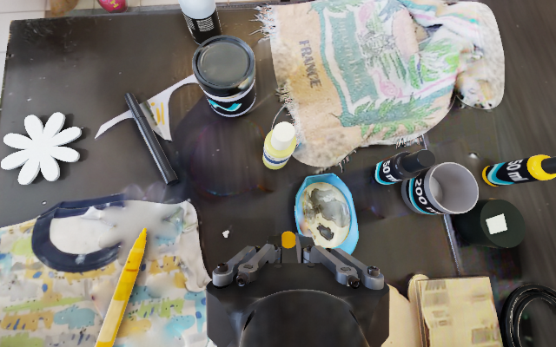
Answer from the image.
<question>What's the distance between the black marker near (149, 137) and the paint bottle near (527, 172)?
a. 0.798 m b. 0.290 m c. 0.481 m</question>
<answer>c</answer>
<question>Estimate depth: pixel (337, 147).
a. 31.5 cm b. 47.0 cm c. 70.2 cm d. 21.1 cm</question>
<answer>a</answer>
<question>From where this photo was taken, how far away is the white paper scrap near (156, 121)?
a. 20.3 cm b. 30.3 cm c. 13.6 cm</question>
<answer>b</answer>
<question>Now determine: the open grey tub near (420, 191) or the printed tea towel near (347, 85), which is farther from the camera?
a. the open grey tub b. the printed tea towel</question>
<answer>b</answer>
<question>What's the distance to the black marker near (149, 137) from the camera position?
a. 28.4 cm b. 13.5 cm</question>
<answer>a</answer>
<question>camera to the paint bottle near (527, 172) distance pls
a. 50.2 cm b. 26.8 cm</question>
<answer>b</answer>
